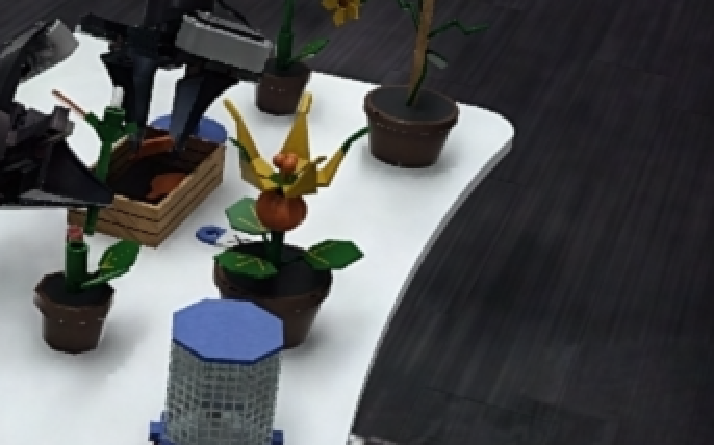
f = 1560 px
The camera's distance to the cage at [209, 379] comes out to 3ft.
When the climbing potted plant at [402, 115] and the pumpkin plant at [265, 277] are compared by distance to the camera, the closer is the pumpkin plant.
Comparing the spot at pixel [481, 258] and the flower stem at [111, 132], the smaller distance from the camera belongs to the flower stem at [111, 132].
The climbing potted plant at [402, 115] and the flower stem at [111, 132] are 1ft apart.
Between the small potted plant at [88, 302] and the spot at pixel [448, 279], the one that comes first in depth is the small potted plant at [88, 302].
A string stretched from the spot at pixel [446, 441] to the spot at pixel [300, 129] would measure 4ft.
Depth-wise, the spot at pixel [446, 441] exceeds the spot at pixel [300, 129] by 4ft.
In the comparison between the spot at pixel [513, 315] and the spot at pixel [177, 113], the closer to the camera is the spot at pixel [177, 113].
